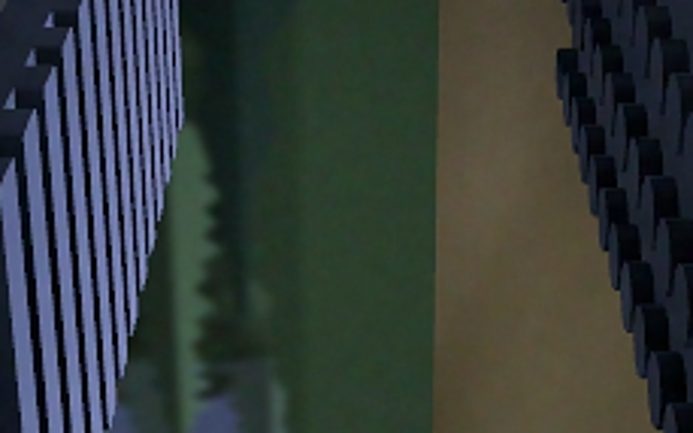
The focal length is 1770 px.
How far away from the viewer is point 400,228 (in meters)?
0.118

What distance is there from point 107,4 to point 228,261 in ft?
0.146

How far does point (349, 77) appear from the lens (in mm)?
114

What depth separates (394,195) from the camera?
11.7 centimetres

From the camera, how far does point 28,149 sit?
58 millimetres

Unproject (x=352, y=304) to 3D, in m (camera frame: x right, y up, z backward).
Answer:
(0.000, -0.006, -0.121)

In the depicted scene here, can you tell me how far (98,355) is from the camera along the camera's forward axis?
0.075 m

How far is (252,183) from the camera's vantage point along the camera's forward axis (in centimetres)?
11.7

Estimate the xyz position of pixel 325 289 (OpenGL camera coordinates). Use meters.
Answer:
(-0.001, -0.005, -0.120)

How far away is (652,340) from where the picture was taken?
7.4 cm

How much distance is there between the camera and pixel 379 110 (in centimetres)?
11.5

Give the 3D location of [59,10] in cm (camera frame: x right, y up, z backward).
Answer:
(-1.1, 0.8, -6.8)

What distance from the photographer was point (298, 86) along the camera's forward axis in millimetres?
114
